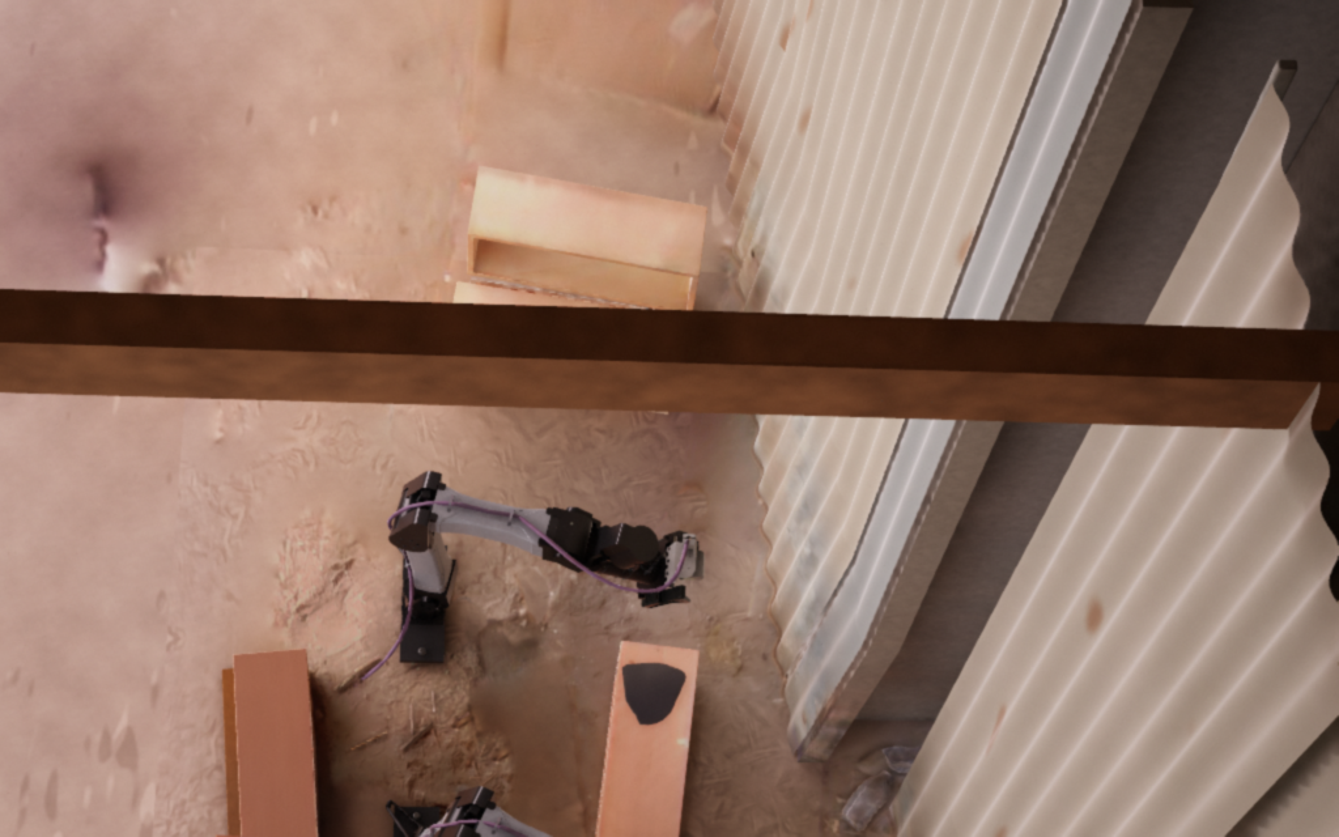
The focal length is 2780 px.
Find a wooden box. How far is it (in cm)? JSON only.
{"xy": [292, 801], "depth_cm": 436.0}
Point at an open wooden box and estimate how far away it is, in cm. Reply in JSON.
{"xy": [664, 238], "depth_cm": 468.2}
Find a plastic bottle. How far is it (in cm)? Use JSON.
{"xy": [878, 791], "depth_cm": 457.8}
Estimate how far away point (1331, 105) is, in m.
2.83
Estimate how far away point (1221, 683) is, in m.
2.67
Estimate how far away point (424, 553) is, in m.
4.40
